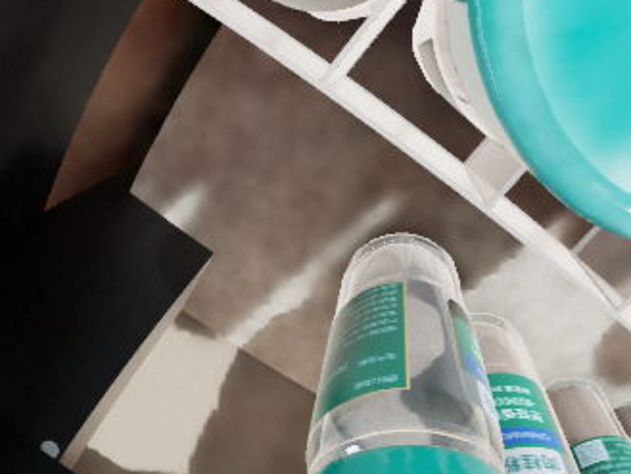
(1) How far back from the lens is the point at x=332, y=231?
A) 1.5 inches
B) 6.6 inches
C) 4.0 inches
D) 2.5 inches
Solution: B
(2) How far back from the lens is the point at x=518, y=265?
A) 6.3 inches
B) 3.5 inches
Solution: A
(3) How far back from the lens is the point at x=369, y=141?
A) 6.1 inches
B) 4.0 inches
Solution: A
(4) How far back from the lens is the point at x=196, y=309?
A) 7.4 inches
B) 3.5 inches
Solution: A
